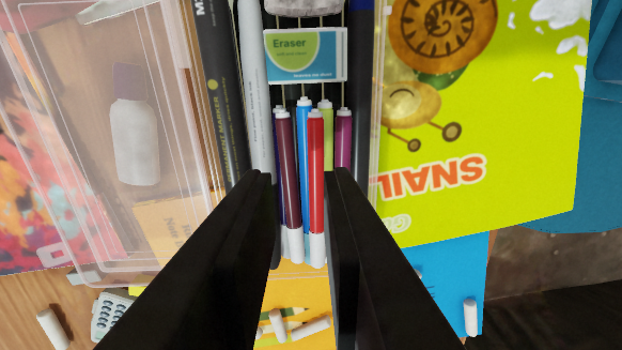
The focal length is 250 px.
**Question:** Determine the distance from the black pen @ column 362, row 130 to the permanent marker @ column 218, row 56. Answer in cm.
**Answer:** Approx. 7.1 centimeters

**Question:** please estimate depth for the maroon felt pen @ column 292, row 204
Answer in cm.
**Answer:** Approx. 13.1 centimeters

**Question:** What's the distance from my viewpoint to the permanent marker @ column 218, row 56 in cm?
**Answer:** Approx. 10.6 centimeters

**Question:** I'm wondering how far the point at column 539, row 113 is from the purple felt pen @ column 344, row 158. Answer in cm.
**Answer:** Approx. 11.8 centimeters

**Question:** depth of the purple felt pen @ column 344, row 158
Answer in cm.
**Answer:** Approx. 12.2 centimeters

